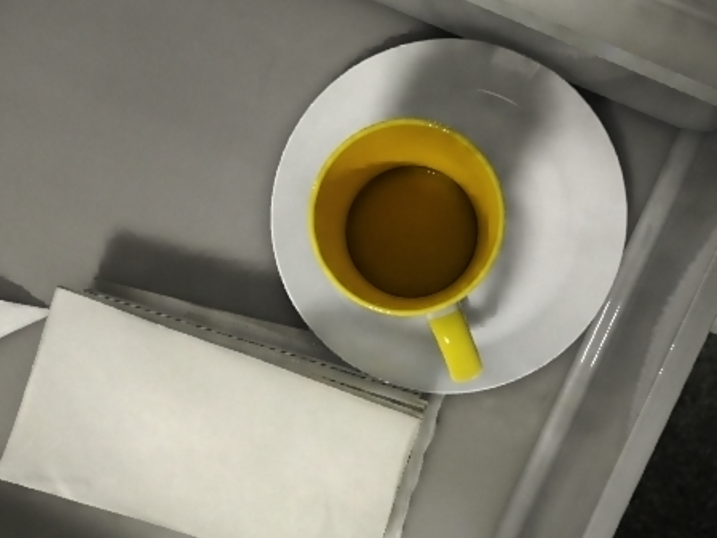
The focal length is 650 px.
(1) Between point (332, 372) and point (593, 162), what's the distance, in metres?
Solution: 0.18 m
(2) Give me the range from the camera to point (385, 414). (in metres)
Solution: 0.31 m
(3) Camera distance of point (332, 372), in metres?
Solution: 0.35 m
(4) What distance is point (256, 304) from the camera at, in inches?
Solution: 15 in
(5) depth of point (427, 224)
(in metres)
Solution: 0.35 m
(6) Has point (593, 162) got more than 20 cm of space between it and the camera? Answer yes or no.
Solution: Yes
